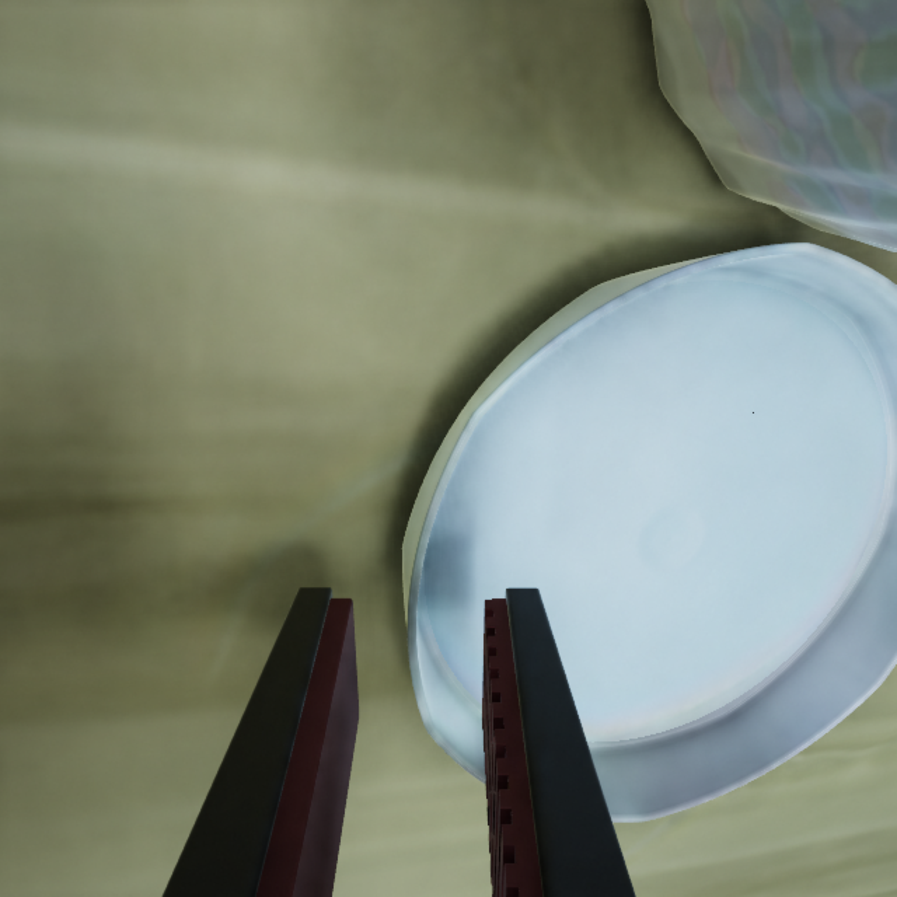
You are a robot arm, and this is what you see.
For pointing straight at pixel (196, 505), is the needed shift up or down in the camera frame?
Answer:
up
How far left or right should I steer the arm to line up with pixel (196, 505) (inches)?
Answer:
left 1.4 in
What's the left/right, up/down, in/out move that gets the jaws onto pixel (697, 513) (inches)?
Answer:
right 2.0 in; up 0.1 in; forward 1.6 in
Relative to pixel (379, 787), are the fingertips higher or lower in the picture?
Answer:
higher
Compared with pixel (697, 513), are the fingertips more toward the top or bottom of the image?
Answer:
bottom
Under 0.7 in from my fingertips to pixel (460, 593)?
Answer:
no
